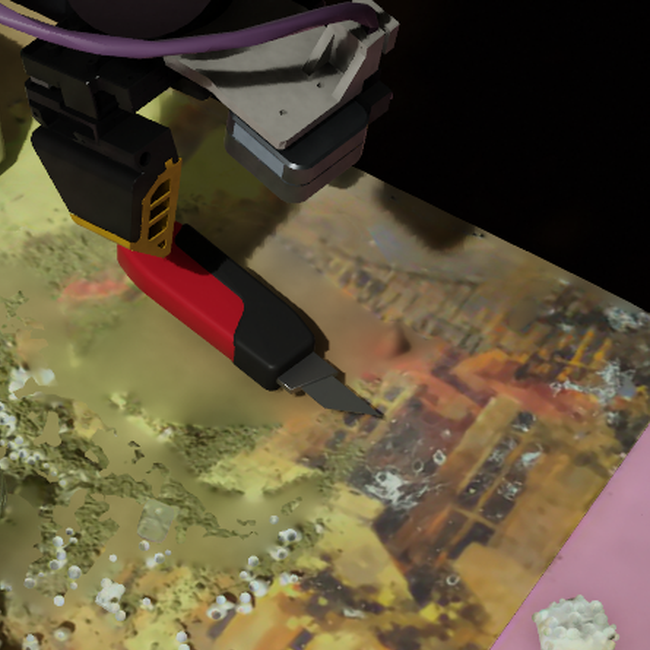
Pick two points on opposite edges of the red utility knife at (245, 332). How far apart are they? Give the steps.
True size ≈ 3.3 cm
Opposite edges: (226, 357), (276, 295)
Apparent size = √((276 − 226)² + (357 − 295)²) = 80 px
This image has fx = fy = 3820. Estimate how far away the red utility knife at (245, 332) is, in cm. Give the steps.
Depth = focal length × true size / apparent size = 3820 × 3.3 / 80 = 157.6 cm
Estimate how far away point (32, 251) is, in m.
1.607
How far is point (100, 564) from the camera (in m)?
1.507
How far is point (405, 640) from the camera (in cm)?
148.6
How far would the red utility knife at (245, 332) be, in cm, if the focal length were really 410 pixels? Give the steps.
Depth = focal length × true size / apparent size = 410 × 3.3 / 80 = 16.9 cm
